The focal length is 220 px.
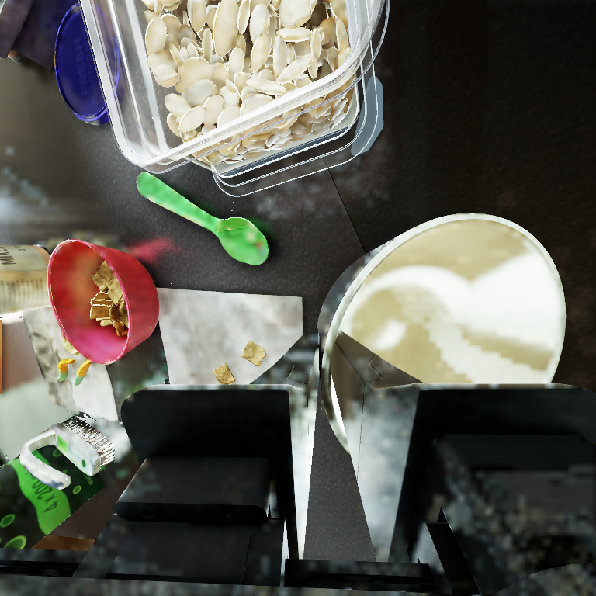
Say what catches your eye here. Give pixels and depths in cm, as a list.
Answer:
- pink bowl (101, 344): 24.5 cm
- green spoon (244, 236): 18.6 cm

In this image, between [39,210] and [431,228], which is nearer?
[431,228]

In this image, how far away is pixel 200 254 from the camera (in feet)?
0.683

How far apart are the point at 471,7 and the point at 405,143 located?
2.57 inches

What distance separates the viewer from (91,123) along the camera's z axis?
0.719ft

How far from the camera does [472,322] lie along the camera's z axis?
5.14 inches

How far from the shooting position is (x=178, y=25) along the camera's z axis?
0.128 metres

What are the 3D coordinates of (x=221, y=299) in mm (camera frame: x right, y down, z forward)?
(-71, 1, 206)

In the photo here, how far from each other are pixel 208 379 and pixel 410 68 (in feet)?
0.950

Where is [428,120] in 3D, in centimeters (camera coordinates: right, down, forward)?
(7.7, -10.5, 13.2)

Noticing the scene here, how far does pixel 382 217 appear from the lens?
5.91 inches

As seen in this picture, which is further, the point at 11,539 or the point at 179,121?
the point at 11,539

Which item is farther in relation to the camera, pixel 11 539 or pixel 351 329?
pixel 11 539

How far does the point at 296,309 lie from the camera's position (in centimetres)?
18.3

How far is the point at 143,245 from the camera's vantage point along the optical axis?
231 millimetres

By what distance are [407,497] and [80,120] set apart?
0.375 meters

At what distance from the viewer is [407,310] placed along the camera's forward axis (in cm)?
14.6

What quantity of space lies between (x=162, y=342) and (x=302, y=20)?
10.91 inches
